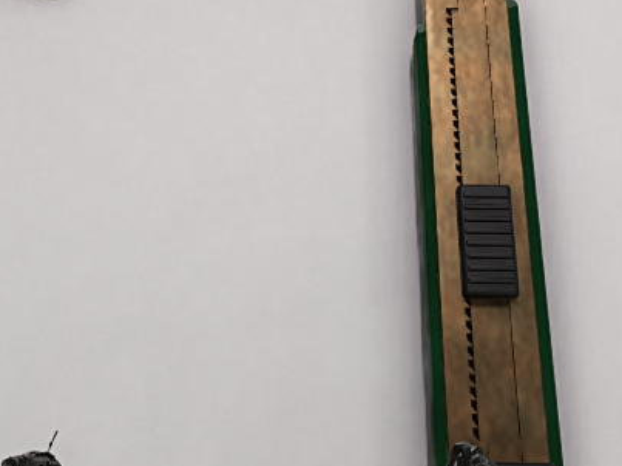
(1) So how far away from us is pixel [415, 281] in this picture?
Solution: 7.7 in
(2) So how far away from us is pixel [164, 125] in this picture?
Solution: 8.1 in
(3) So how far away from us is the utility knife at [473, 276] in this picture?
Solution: 7.1 in
